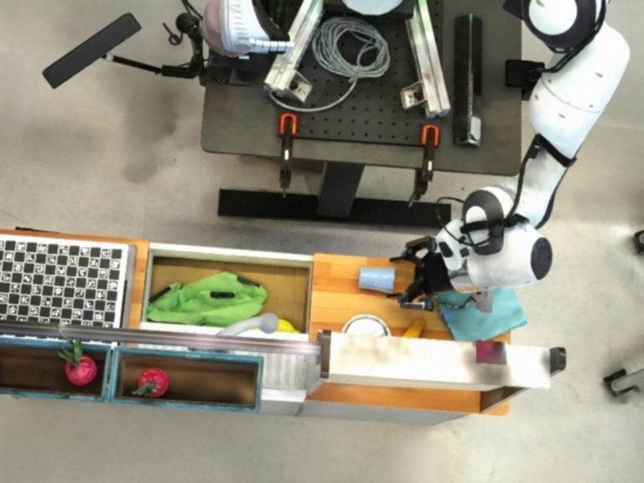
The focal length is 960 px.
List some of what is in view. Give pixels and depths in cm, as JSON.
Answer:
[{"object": "grey faucet", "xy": [270, 323], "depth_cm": 170.0}, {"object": "red radish toy", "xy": [153, 376], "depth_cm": 166.1}, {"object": "light blue cup", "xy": [366, 279], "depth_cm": 185.6}]

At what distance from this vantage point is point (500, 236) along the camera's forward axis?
1607 mm

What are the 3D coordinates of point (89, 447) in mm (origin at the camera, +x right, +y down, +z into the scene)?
(-565, 500, 2339)

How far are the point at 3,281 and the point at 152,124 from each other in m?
0.841

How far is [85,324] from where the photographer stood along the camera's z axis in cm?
180.2

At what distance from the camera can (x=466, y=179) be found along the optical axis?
2.563 metres

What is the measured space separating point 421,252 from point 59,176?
959 millimetres

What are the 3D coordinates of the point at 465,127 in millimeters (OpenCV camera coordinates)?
(268, -212, 1798)

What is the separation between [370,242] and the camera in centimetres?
250.5

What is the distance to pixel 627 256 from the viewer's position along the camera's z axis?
254.3 cm

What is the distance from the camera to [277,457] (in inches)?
93.02

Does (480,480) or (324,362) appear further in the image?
(480,480)

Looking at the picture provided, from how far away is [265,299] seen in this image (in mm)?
1956

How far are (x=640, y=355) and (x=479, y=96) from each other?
1.011m

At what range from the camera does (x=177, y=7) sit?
262.5cm

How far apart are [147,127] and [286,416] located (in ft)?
2.742

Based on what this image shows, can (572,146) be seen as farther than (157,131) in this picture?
No

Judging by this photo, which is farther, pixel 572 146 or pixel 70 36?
pixel 70 36
